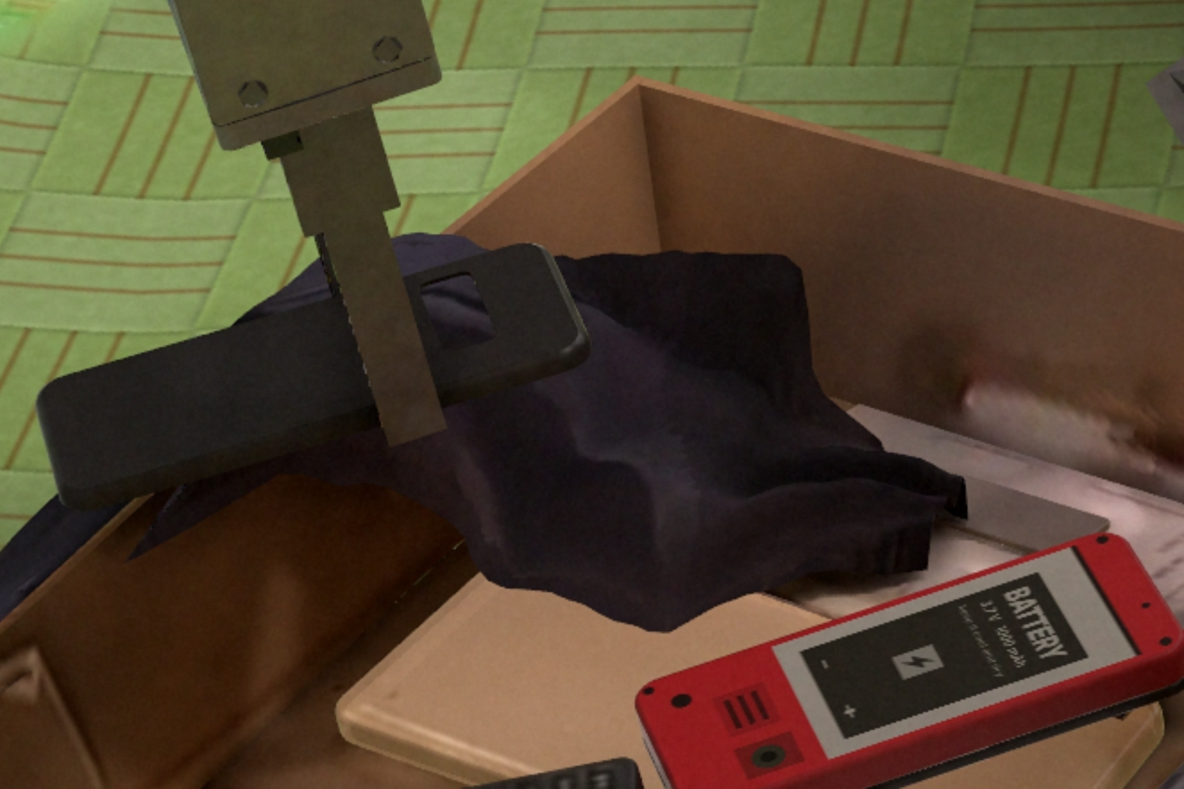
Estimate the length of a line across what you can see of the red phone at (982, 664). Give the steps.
Real span ≈ 11.3 cm
Edges: (658, 773), (1167, 603)
Span in the image = √((1167 − 658)² + (773 − 603)²) = 537 px
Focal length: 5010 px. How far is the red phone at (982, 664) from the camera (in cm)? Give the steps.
Depth = focal length × real span ÷ span in the image = 5010 × 11.3 ÷ 537 = 105.4 cm
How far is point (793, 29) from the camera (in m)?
1.32
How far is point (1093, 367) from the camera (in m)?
1.12
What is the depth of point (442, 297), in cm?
111.3
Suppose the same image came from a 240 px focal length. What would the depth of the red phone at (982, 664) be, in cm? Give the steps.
Depth = focal length × real span ÷ span in the image = 240 × 11.3 ÷ 537 = 5.1 cm
